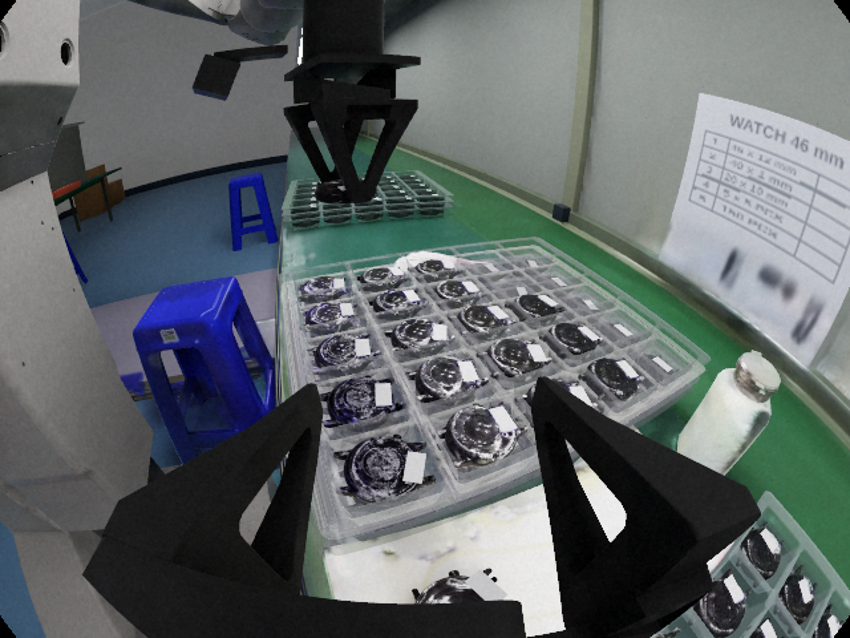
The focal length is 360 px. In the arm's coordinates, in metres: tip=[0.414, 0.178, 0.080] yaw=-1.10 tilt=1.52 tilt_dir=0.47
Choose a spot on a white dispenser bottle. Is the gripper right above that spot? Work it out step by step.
White dispenser bottle: at (724, 423)
Spot straight below the gripper: (422, 504)
Offset right in the image ≈ 0.211 m
Offset up in the image ≈ 0.025 m
Image right, in the arm's axes = (cos(yaw), sin(yaw)) = (cos(-1.10), sin(-1.10)) = (0.454, -0.891)
Image up, in the arm's axes = (-sin(yaw), cos(yaw)) = (0.891, 0.454)
Move = offset right × image right + offset up × image up = 0.211 × (0.454, -0.891) + 0.025 × (0.891, 0.454) = (0.118, -0.177) m
Target = tip + move = (0.414, 0.178) + (0.118, -0.177) = (0.532, 0.001) m
Length of the move = √(0.118² + (-0.177)²) = 0.213 m
Lined up (within 0.02 m)? 0.213 ≥ 0.02, so no
